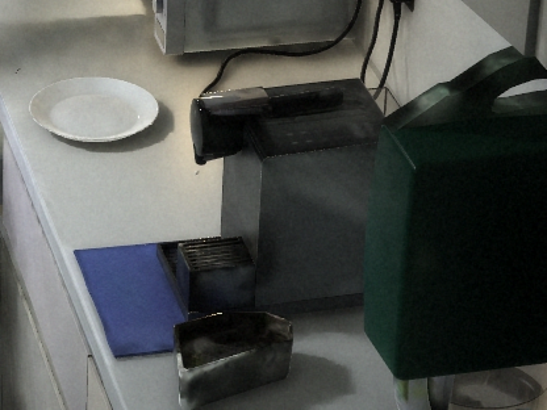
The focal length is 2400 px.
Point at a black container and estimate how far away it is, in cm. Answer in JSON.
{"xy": [258, 352], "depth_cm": 288.8}
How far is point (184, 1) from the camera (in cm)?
359.6
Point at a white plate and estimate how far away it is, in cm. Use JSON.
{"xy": [69, 101], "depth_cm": 352.8}
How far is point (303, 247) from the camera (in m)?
3.009
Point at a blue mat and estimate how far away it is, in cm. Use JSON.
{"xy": [112, 284], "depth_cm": 310.2}
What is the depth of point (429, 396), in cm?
272.1
